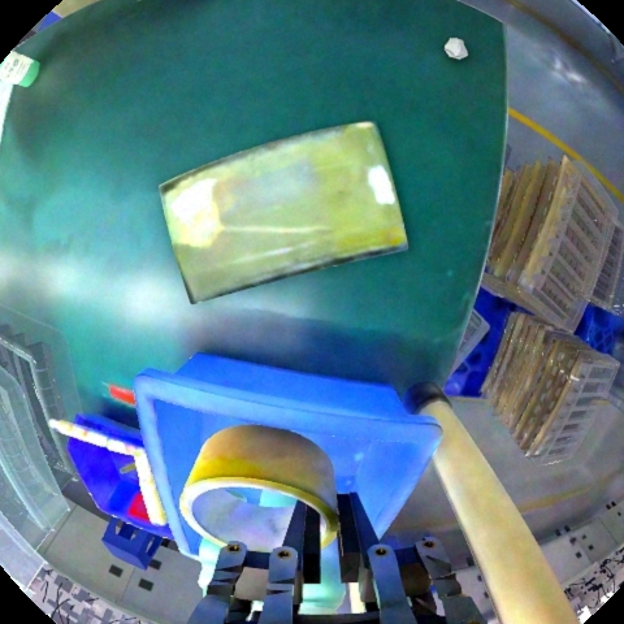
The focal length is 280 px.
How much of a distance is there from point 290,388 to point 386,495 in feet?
0.34

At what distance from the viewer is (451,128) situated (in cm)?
15.6

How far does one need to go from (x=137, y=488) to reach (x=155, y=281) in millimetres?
279

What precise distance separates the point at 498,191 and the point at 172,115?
256 mm

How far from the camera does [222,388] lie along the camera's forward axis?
0.14m

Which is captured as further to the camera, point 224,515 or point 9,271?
point 9,271

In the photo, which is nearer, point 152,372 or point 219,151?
point 152,372

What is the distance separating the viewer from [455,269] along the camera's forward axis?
18.6cm

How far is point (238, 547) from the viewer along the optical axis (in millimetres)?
80

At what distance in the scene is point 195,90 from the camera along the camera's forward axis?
0.499ft

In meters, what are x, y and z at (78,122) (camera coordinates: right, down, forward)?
(-0.219, -0.176, 0.153)

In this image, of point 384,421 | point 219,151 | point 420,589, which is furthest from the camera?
point 219,151

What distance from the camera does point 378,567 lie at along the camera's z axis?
0.07 m

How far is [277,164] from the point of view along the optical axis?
6.56 inches

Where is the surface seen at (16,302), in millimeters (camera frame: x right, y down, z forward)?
(-360, -13, 203)

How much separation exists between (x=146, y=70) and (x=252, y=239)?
189 millimetres

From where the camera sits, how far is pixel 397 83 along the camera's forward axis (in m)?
0.15
